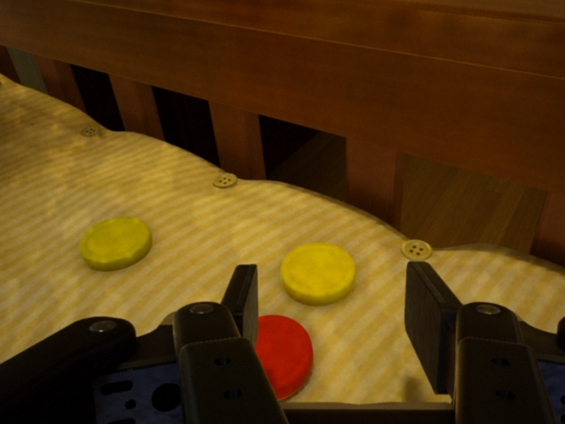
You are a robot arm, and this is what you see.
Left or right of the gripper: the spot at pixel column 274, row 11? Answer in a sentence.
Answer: Compared with the jaws, the spot at pixel column 274, row 11 is off to the left.
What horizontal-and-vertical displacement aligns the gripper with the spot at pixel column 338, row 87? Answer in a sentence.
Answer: To line the gripper up with the spot at pixel column 338, row 87, it should move 9 mm to the right and 65 mm up.
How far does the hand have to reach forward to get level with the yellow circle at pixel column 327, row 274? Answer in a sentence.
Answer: To be level with the yellow circle at pixel column 327, row 274, the gripper must still advance 54 mm.
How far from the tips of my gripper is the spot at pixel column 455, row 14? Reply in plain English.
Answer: Straight-line range from the fingertips to the spot at pixel column 455, row 14: 104 mm.
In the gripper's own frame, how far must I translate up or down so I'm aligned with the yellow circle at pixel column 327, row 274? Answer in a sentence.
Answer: For the arm to point straight at the yellow circle at pixel column 327, row 274, its up/down shift in gripper coordinates is 13 mm down.
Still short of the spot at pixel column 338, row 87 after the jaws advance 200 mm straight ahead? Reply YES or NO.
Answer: NO.
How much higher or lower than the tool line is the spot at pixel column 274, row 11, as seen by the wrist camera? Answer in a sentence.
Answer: Looking through the wrist camera, the vertical separation between the gripper's forward line and the spot at pixel column 274, row 11 is 95 mm up.
